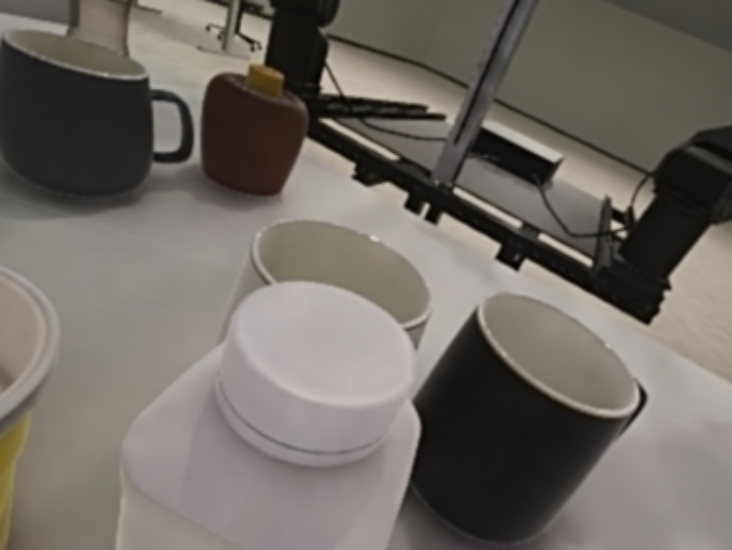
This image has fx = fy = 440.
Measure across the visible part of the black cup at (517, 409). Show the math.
True size: about 12.1 cm
Edges: (435, 512), (585, 326)
Size in the image = sqrt((585 - 435)^2 + (512 - 326)^2) = 239 px
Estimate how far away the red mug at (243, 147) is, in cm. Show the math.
True size: about 9.0 cm
Edges: (229, 190), (261, 93)
Size in the image = sqrt((261 - 229)^2 + (190 - 93)^2) = 102 px
Distance from the camera = focal length * true size / size in the image = 440 * 9.0 / 102 = 38.8 cm
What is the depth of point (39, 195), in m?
0.298
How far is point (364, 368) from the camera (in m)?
0.087
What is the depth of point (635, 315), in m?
0.644
